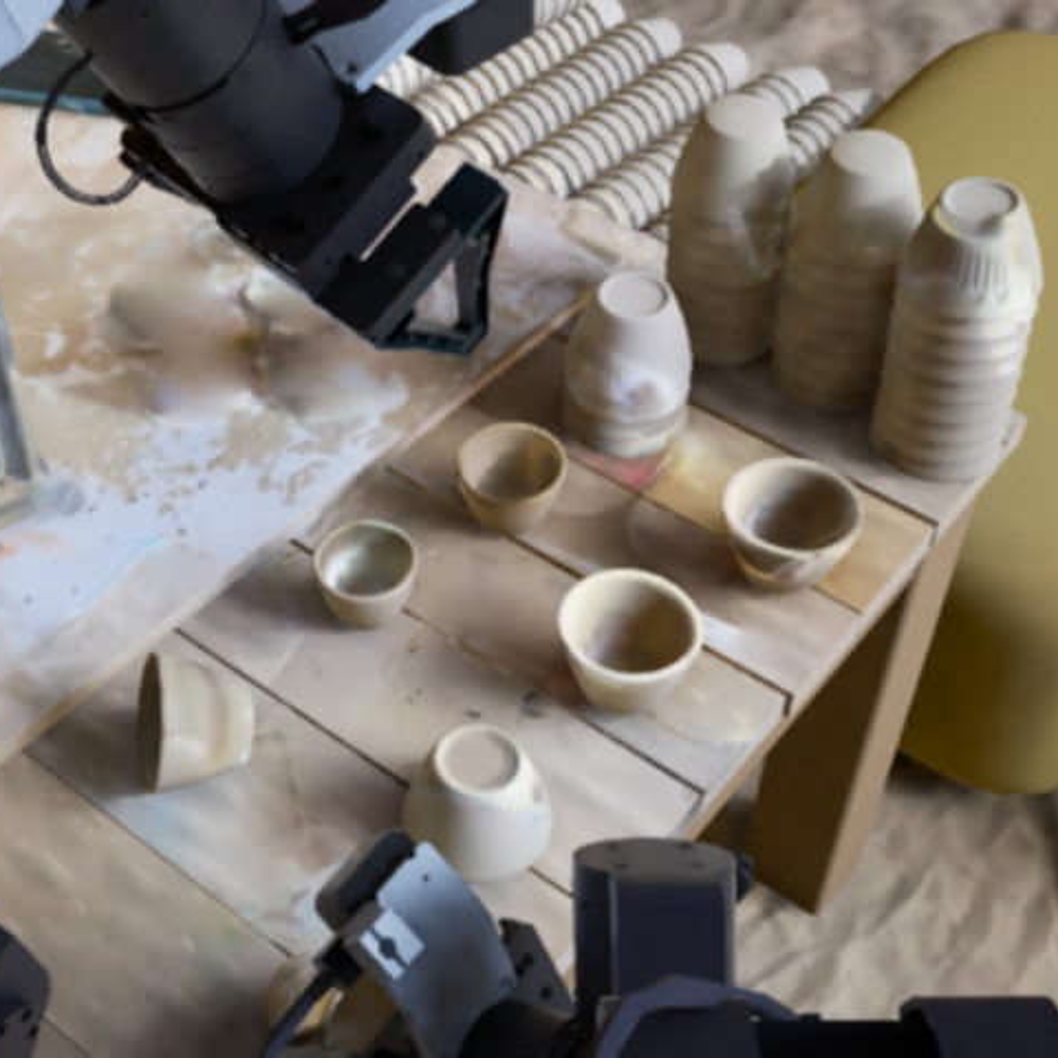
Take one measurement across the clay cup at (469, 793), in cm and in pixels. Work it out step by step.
Actual span ≈ 7.2 cm
Opposite edges: (425, 758), (542, 852)
Span in the image = √((542 - 425)² + (852 - 758)²) = 150 px
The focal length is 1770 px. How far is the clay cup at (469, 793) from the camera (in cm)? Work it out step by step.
Depth = focal length × actual span / span in the image = 1770 × 7.2 / 150 = 85.0 cm
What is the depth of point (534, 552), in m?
0.963
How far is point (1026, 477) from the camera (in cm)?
125.0
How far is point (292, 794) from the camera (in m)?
0.866
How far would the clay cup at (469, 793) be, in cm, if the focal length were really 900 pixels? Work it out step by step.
Depth = focal length × actual span / span in the image = 900 × 7.2 / 150 = 43.2 cm
